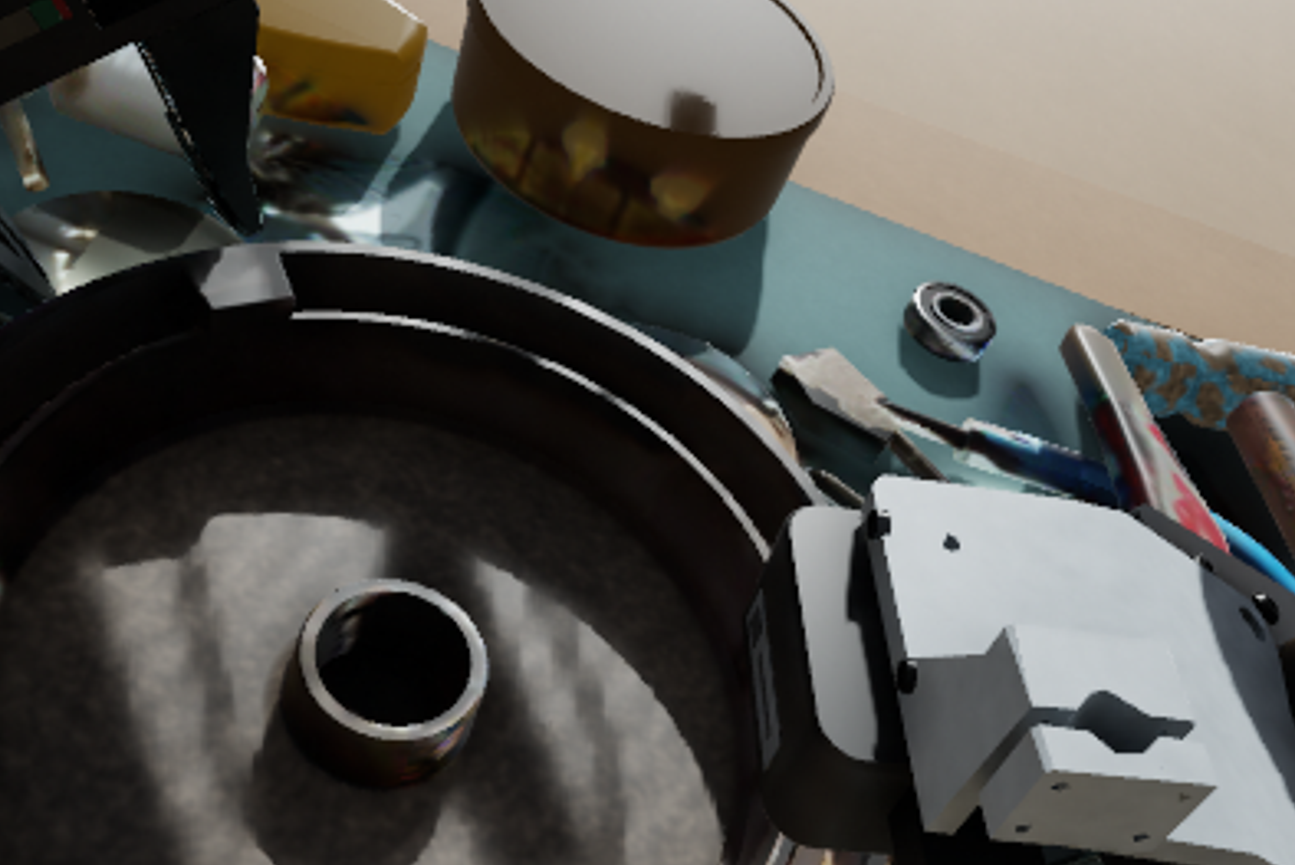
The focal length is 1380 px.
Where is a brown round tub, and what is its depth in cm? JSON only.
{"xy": [603, 113], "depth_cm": 37.9}
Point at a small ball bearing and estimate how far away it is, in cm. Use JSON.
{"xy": [958, 310], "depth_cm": 43.3}
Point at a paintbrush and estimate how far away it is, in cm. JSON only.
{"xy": [1086, 346], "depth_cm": 39.8}
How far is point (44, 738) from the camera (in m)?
0.240
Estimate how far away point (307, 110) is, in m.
0.401
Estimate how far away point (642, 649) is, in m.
0.292
